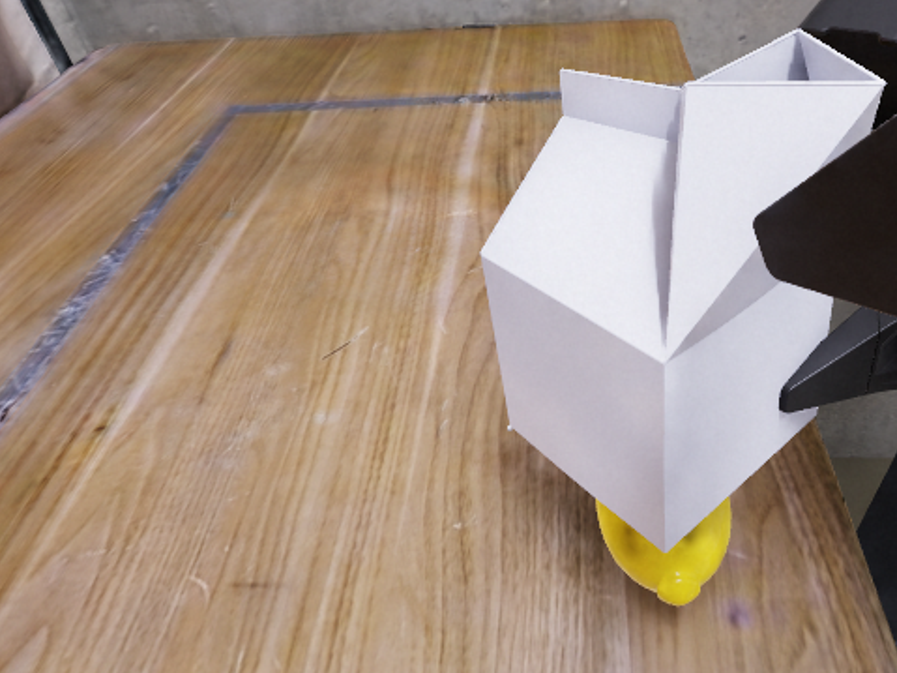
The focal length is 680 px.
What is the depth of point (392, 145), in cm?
63.5
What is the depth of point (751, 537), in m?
0.320
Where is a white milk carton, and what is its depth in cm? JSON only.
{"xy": [652, 405], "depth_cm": 17.1}
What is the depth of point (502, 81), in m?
0.730
